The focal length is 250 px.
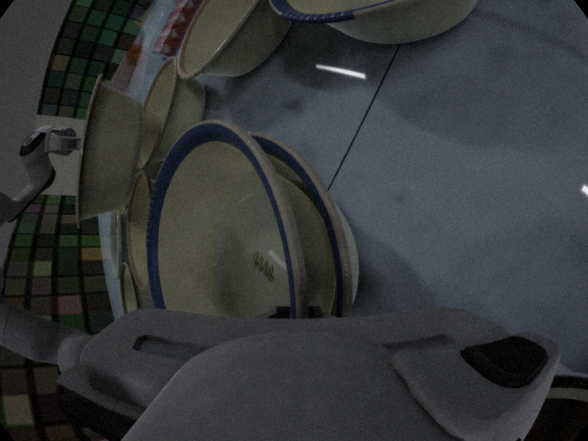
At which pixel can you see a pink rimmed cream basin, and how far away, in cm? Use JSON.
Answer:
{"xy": [99, 153], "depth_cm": 33.3}

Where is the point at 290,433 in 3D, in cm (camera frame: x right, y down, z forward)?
(0.0, 2.6, 2.2)

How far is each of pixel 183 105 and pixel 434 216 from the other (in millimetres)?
612

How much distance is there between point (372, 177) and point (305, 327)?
0.805 feet

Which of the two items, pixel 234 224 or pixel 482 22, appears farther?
pixel 234 224

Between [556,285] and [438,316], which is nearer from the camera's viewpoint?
[438,316]

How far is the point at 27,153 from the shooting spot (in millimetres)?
385

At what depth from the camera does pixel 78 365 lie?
0.068 m

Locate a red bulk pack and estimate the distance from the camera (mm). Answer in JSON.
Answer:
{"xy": [181, 11], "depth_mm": 805}

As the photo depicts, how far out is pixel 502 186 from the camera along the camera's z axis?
0.659 feet

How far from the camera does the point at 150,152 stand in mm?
717

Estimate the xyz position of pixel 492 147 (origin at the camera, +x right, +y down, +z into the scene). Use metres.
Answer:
(0.225, -0.082, 0.206)

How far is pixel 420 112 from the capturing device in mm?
263

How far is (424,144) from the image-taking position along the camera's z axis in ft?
0.862

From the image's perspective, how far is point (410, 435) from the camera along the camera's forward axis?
21mm

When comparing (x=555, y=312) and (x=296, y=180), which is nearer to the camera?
(x=555, y=312)

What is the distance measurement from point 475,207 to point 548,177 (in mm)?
101

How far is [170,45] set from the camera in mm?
892

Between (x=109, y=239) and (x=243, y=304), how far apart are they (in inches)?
43.59
